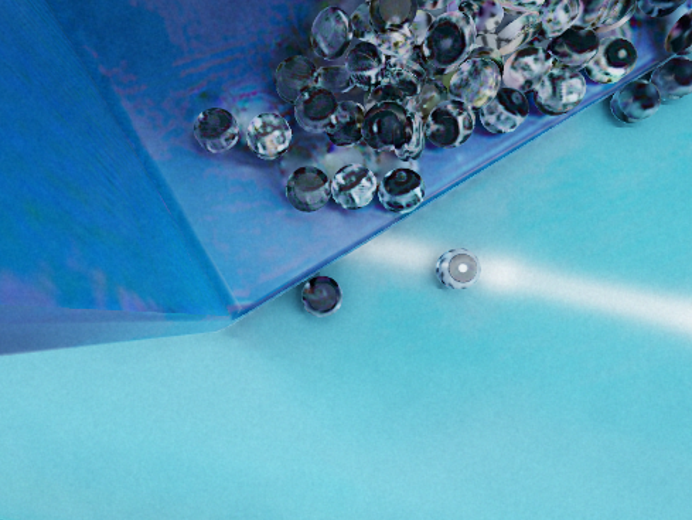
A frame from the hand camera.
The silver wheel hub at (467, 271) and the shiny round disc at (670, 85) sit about 15.7 centimetres from each other.
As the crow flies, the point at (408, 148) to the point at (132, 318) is 13.6 centimetres.
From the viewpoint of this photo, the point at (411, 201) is 17.8 centimetres away.
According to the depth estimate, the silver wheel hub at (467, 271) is 19.7 centimetres from the camera.
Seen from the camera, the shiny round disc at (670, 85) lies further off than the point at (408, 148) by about 5.7 centimetres.
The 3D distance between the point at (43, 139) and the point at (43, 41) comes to 8.6 centimetres.
